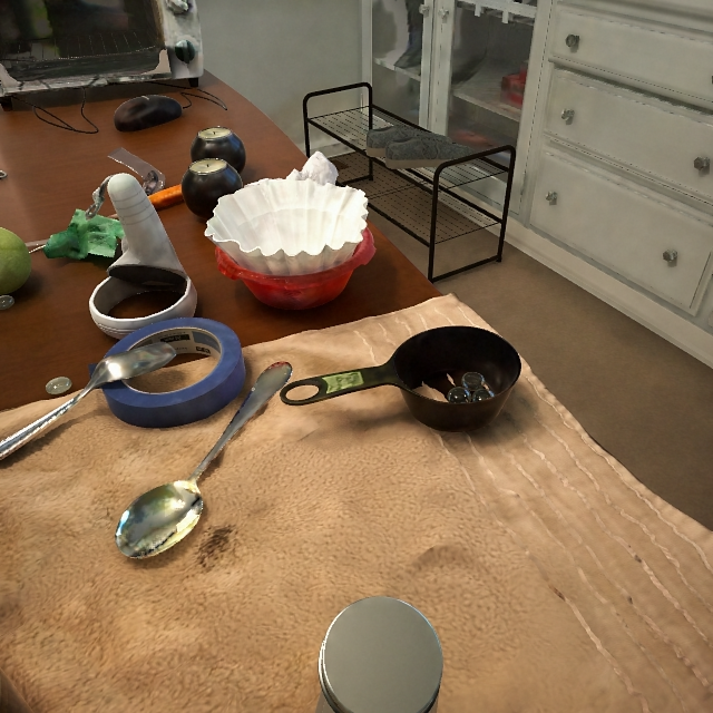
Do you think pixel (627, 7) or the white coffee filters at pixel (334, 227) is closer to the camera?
The white coffee filters at pixel (334, 227)
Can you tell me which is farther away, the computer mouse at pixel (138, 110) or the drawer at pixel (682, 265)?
The drawer
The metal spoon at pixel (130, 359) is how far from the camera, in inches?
18.4 inches
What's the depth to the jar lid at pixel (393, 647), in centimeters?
21.8 centimeters
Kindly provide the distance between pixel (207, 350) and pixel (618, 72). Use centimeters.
150.4 centimeters
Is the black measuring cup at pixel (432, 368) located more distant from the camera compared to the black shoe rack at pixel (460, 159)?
Nope
